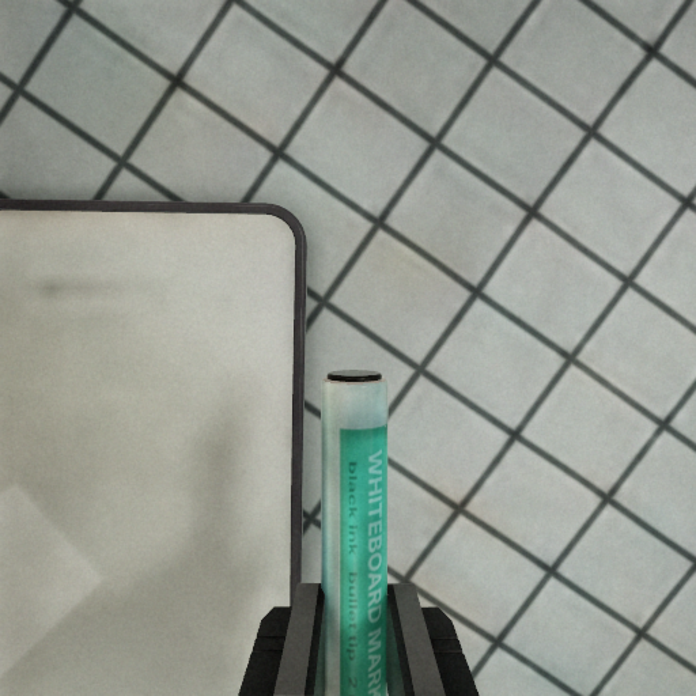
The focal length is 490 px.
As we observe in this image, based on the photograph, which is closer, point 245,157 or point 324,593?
point 324,593

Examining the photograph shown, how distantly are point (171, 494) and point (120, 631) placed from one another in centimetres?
6.0

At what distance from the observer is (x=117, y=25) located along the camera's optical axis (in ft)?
0.615

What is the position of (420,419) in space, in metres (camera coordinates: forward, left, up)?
(0.199, -0.029, -0.029)

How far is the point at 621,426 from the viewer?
0.656 feet

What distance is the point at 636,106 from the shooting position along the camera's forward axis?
0.191 metres

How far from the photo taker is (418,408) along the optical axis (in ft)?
0.652

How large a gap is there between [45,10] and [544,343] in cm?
23.1

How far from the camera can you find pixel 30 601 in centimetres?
19.6

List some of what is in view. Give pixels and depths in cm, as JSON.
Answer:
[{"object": "marker", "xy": [360, 525], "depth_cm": 10.5}]

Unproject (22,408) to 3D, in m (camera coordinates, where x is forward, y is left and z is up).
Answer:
(0.190, 0.126, -0.023)

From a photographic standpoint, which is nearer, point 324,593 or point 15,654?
point 324,593

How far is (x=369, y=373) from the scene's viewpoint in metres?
0.110

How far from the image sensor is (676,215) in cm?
19.4

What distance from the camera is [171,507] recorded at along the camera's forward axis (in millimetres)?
194

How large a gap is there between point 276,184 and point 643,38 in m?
0.152

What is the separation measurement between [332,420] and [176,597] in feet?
0.458

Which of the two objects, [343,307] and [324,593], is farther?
[343,307]
